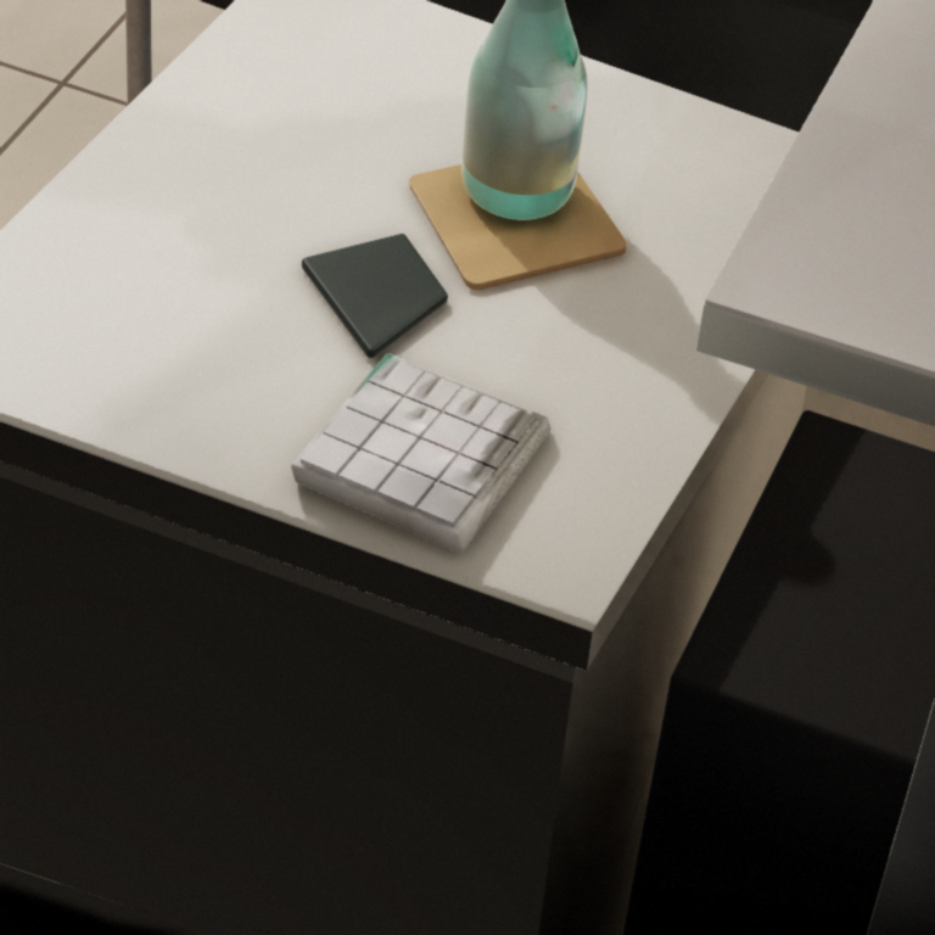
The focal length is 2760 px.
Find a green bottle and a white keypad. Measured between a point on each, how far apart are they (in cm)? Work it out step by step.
Green bottle: pixel (524, 57), depth ≈ 148.0 cm
White keypad: pixel (410, 442), depth ≈ 139.8 cm
Gap across the image ≈ 21.5 cm
Depth gap = 148.0 − 139.8 = 8.2 cm
Straight-line distance = √(gap across the image² + depth gap²) = √(21.5² + 8.2²) = 23.0 cm
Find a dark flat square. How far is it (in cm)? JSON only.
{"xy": [371, 294], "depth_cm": 149.6}
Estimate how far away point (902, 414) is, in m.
1.191
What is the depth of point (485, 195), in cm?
154.1
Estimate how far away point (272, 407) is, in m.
1.438
